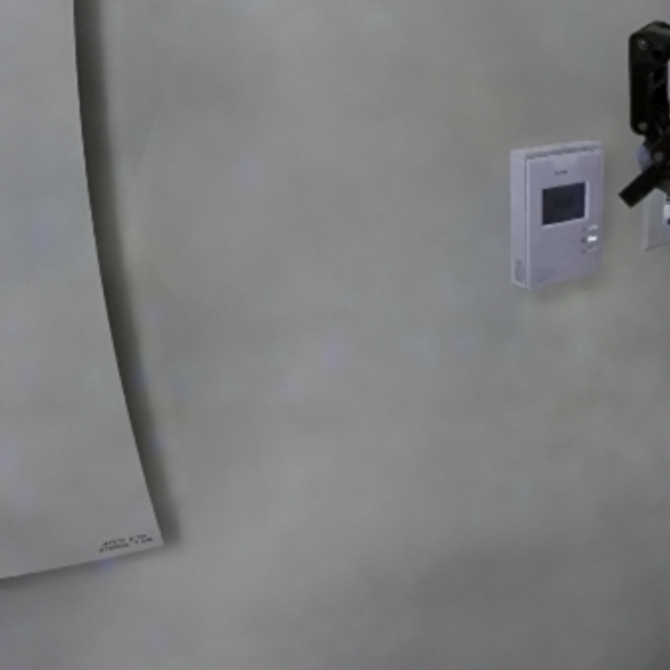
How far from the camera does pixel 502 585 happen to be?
74.0 cm

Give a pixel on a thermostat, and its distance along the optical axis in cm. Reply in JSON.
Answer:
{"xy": [563, 211], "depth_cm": 56.3}

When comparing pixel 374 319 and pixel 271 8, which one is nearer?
pixel 271 8

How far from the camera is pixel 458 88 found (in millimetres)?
514

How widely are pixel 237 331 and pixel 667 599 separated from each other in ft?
2.453

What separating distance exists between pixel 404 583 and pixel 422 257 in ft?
1.091

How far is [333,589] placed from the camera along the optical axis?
65.3 centimetres

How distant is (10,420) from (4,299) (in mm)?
87

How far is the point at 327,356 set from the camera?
1.839ft

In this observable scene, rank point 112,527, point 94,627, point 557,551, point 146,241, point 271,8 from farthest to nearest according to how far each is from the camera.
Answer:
point 557,551 → point 94,627 → point 112,527 → point 146,241 → point 271,8

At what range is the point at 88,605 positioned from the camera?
0.569m

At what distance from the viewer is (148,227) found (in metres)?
0.476

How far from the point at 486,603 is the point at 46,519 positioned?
0.465m

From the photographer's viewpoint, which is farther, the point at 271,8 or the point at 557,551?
the point at 557,551

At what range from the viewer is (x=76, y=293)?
1.495 feet

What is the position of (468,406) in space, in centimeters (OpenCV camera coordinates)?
(11.6, 6.5, 62.9)

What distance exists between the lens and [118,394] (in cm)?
49.1

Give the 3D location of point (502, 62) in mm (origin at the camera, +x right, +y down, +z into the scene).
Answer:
(127, -211, 518)
